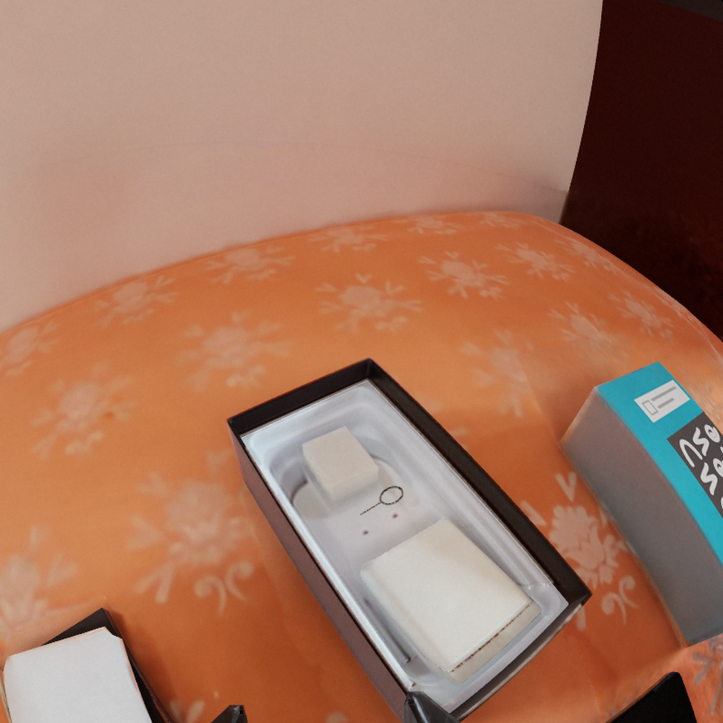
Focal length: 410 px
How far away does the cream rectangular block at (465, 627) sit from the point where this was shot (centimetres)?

14.8 centimetres

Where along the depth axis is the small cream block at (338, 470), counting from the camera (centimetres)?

20.5 centimetres

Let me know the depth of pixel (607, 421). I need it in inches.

9.3 inches

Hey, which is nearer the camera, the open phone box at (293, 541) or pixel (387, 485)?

The open phone box at (293, 541)

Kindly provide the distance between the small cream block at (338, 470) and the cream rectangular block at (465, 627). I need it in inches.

4.0 inches

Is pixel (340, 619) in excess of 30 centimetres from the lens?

No

